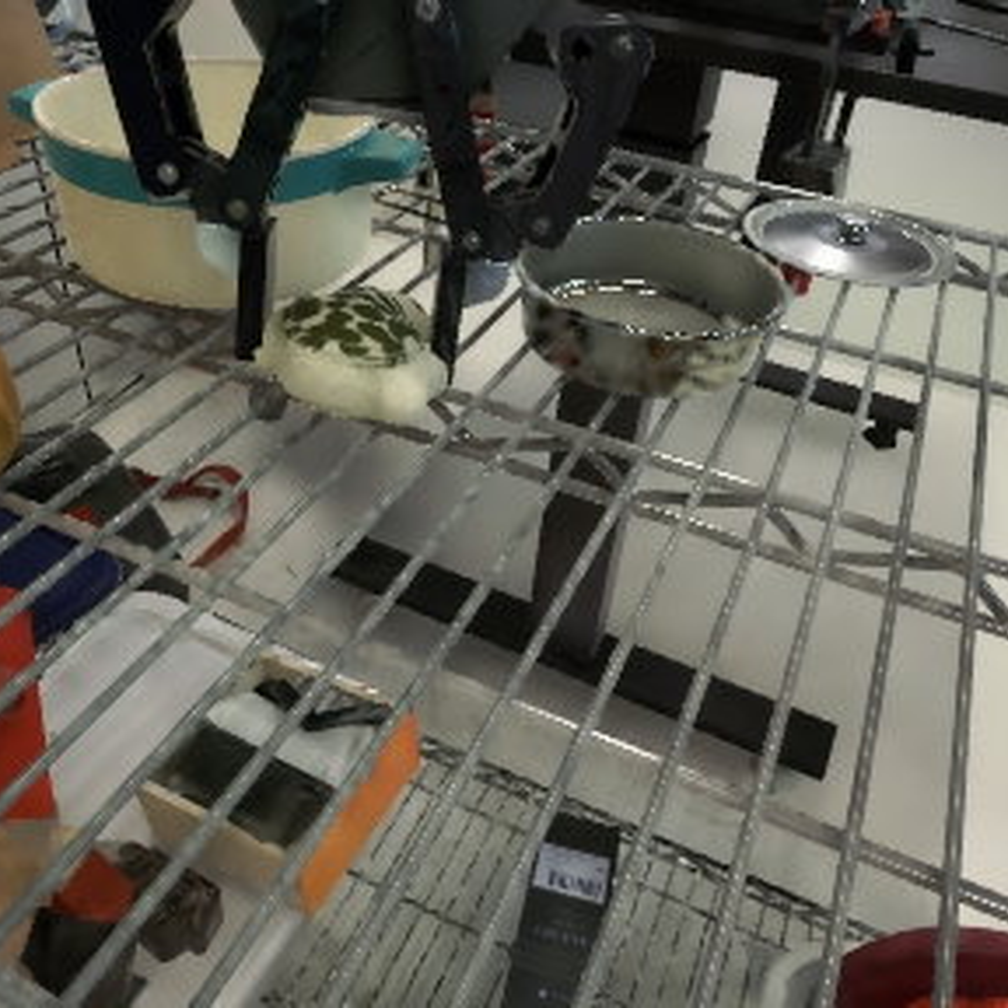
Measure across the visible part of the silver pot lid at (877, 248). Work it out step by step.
True size ≈ 9.8 cm
Edge pixels: (742, 221), (958, 265)
Apparent size = √((958 - 742)² + (265 - 221)²) = 220 px
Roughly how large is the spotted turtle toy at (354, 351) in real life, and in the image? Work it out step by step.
True size ≈ 5.4 cm
Edge pixels: (262, 335), (447, 367)
Apparent size = √((447 - 262)² + (367 - 335)²) = 188 px
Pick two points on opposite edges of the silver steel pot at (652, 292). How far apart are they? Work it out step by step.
True size ≈ 8.8 cm
Edge pixels: (521, 298), (779, 317)
Apparent size = √((779 - 521)² + (317 - 298)²) = 259 px
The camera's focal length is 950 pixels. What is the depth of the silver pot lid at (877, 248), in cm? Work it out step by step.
Depth = focal length · true size / apparent size = 950 · 9.8 / 220 = 42.3 cm
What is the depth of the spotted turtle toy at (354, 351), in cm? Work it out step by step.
Depth = focal length · true size / apparent size = 950 · 5.4 / 188 = 27.3 cm
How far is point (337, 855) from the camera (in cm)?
60.2
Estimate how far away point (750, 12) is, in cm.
63.1
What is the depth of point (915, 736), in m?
1.14
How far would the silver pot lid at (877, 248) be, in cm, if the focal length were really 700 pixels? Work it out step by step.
Depth = focal length · true size / apparent size = 700 · 9.8 / 220 = 31.2 cm
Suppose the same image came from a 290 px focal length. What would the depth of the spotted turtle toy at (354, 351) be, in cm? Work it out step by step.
Depth = focal length · true size / apparent size = 290 · 5.4 / 188 = 8.3 cm
